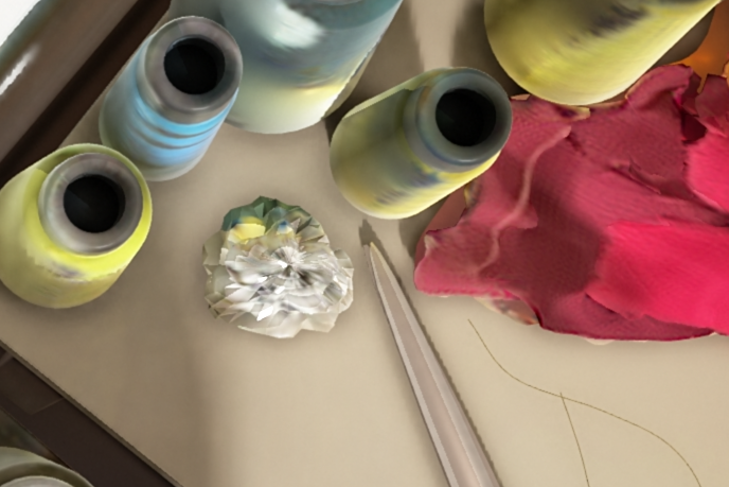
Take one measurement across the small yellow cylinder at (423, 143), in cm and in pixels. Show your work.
Physical size ~ 4.3 cm
Edge pixels: (395, 87), (448, 193)
Apparent size = sqrt((448 - 395)**2 + (193 - 87)**2) = 119 px
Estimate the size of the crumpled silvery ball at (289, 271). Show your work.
Physical size ~ 5.9 cm
Edge pixels: (202, 249), (351, 287)
Apparent size = sqrt((351 - 202)**2 + (287 - 249)**2) = 154 px
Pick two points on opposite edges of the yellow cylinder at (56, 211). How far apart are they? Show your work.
Physical size ~ 5.3 cm
Edge pixels: (19, 174), (119, 274)
Apparent size = sqrt((119 - 19)**2 + (274 - 174)**2) = 141 px
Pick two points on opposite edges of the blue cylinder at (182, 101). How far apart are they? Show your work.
Physical size ~ 4.0 cm
Edge pixels: (128, 63), (219, 128)
Apparent size = sqrt((219 - 128)**2 + (128 - 63)**2) = 112 px
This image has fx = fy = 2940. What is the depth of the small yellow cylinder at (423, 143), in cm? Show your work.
Depth = focal length * physical size / apparent size = 2940 * 4.3 / 119 = 106.2 cm
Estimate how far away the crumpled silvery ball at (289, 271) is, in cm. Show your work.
Depth = focal length * physical size / apparent size = 2940 * 5.9 / 154 = 112.6 cm
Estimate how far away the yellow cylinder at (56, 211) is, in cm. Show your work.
Depth = focal length * physical size / apparent size = 2940 * 5.3 / 141 = 110.5 cm
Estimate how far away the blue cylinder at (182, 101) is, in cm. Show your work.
Depth = focal length * physical size / apparent size = 2940 * 4.0 / 112 = 105.0 cm
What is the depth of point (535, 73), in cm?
111.6
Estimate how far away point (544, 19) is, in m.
1.07
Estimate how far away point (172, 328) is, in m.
1.13
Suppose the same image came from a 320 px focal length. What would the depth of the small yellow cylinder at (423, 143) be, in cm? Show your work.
Depth = focal length * physical size / apparent size = 320 * 4.3 / 119 = 11.6 cm
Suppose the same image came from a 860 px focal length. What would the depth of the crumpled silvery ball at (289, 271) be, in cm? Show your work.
Depth = focal length * physical size / apparent size = 860 * 5.9 / 154 = 32.9 cm
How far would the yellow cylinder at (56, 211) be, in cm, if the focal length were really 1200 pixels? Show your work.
Depth = focal length * physical size / apparent size = 1200 * 5.3 / 141 = 45.1 cm
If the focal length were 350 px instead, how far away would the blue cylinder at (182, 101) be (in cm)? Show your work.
Depth = focal length * physical size / apparent size = 350 * 4.0 / 112 = 12.5 cm
